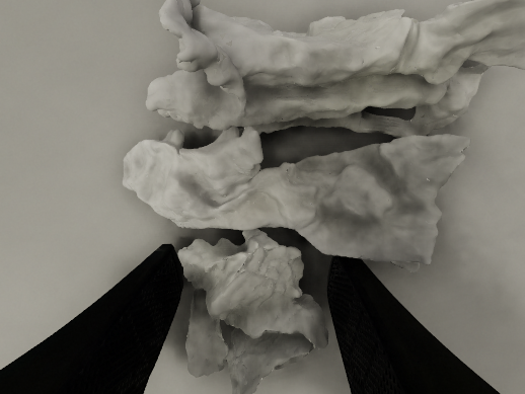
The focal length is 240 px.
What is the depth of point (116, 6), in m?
0.09
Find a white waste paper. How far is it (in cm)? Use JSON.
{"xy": [259, 310], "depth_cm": 7.8}
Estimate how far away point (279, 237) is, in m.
0.10
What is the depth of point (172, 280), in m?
0.08
